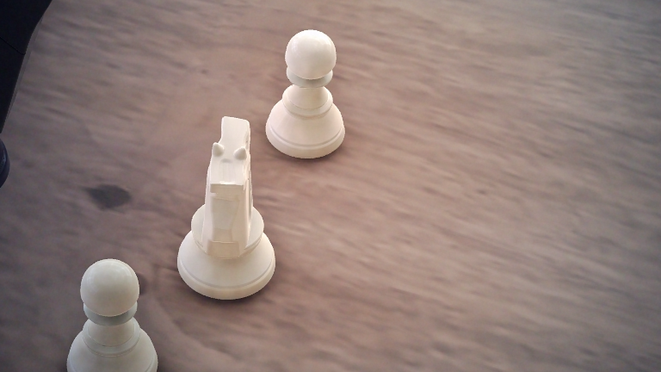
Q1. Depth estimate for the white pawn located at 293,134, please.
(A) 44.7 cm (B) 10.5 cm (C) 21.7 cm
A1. A

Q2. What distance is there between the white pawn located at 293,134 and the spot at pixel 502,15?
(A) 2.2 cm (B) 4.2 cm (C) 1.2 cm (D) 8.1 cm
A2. D

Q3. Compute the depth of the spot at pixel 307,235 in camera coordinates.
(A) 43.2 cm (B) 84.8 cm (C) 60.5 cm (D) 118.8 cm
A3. A

